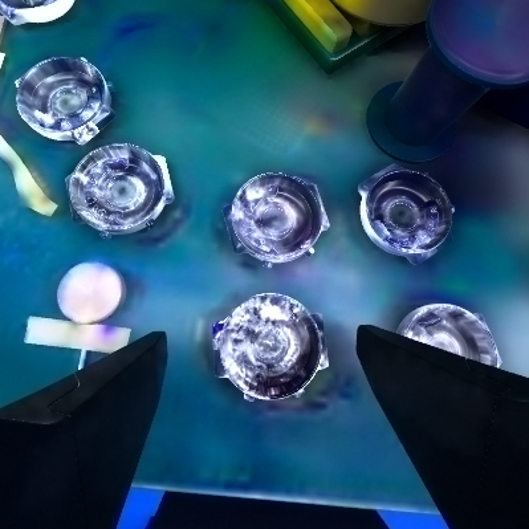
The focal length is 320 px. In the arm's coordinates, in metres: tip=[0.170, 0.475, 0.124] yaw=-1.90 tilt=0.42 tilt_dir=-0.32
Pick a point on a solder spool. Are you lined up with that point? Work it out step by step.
Solder spool: pixel (496, 36)
Going straight down, the gripper lands at: (255, 336)
Gap right in the image ≈ 0.091 m
Gap up in the image ≈ 0.108 m
Image right, in the arm's axes = (cos(yaw), sin(yaw)) = (cos(-1.90), sin(-1.90)) = (-0.323, -0.946)
Image up, in the arm's axes = (-sin(yaw), cos(yaw)) = (0.946, -0.323)
Move = gap right × image right + gap up × image up = 0.091 × (-0.323, -0.946) + 0.108 × (0.946, -0.323) = (0.073, -0.121) m
Goal = tip + move = (0.170, 0.475) + (0.073, -0.121) = (0.243, 0.354) m
Length of the move = √(0.073² + (-0.121)²) = 0.141 m
Lined up (within 0.02 m)? 0.141 ≥ 0.02, so no
